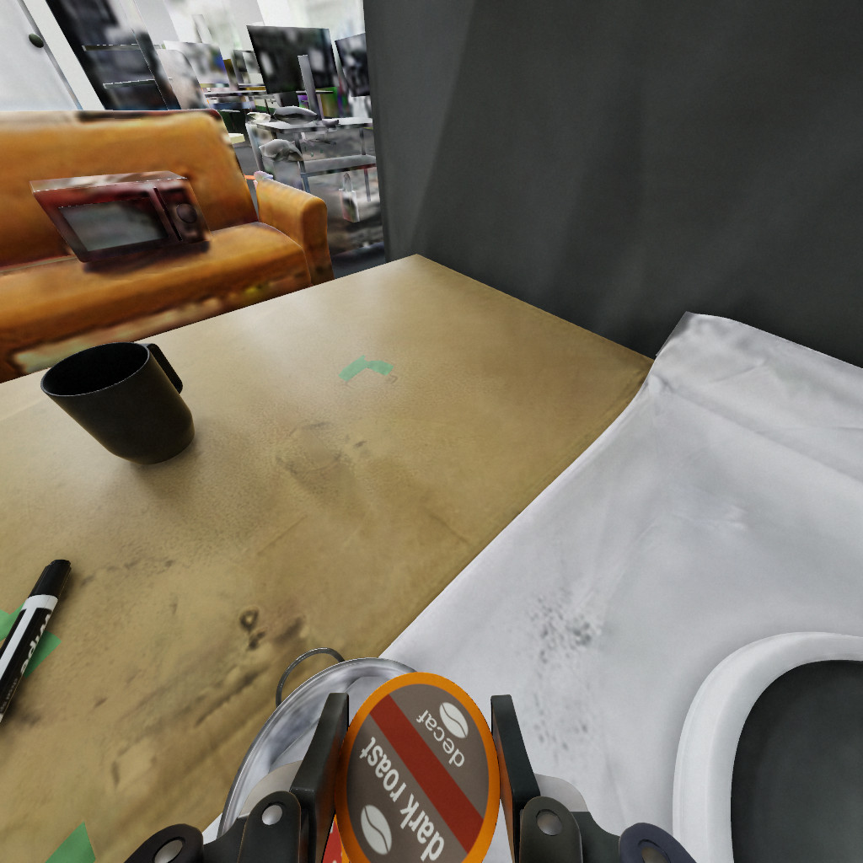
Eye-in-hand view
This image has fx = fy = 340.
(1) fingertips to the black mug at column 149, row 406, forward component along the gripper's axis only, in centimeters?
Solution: 19.3 cm
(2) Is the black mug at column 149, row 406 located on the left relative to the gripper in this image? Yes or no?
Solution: yes
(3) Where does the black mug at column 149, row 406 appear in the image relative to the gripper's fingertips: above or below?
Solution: above
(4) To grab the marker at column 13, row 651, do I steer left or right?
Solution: left
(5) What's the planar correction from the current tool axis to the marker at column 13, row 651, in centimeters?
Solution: left 28.2 cm / down 4.2 cm
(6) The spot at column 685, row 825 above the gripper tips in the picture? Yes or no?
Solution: no
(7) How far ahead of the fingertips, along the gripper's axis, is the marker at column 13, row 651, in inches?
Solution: 4.6 in
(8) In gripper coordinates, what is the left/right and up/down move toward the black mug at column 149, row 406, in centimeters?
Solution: left 26.2 cm / up 13.7 cm
